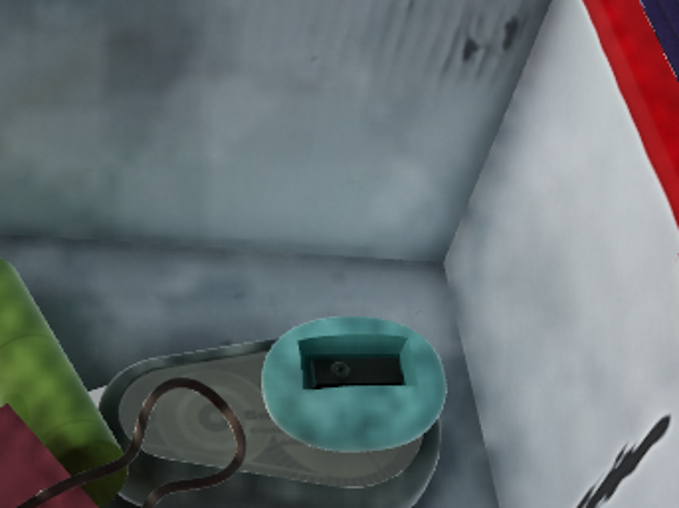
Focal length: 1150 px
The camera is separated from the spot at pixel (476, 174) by 294 mm.
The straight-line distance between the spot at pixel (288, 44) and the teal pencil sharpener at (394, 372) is 78 mm.
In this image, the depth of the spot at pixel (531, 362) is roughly 255 mm.
